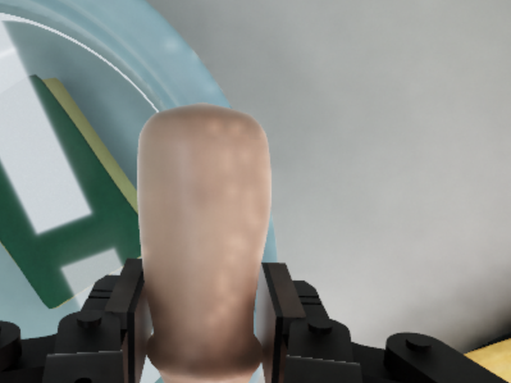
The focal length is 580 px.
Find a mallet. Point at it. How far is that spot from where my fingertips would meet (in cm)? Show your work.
Where the fingertips would meet: pixel (205, 302), depth ≈ 15.6 cm
Mallet: pixel (201, 356), depth ≈ 13.5 cm
Forward = object depth - fingertip depth = 13.5 - 15.6 = -2.1 cm
Right of the fingertips ≈ 0.0 cm
Down from the fingertips ≈ 1.0 cm
Straight-line distance = √(forward² + right² + down²) = √((-2.1)² + 0.0² + 1.0²) = 2.3 cm
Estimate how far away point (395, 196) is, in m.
0.301
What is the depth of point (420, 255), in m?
0.310
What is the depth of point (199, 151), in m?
0.119
